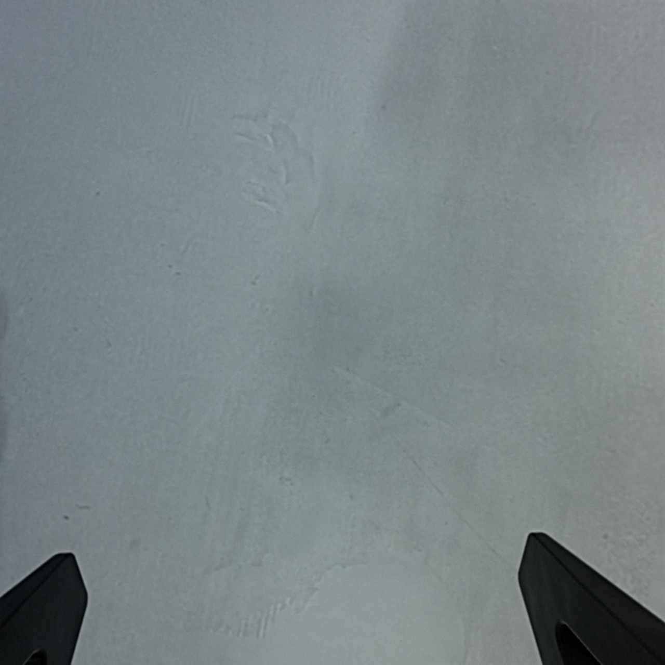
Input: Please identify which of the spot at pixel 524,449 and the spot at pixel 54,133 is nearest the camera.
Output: the spot at pixel 524,449
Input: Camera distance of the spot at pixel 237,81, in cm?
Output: around 24.6cm
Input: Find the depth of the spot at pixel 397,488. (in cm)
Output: around 20.0cm
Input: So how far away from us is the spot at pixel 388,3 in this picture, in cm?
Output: around 24.0cm
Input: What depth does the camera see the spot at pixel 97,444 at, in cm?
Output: around 22.4cm
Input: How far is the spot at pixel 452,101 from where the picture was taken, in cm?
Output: around 22.6cm
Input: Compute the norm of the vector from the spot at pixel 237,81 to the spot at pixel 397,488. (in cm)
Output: around 22.0cm
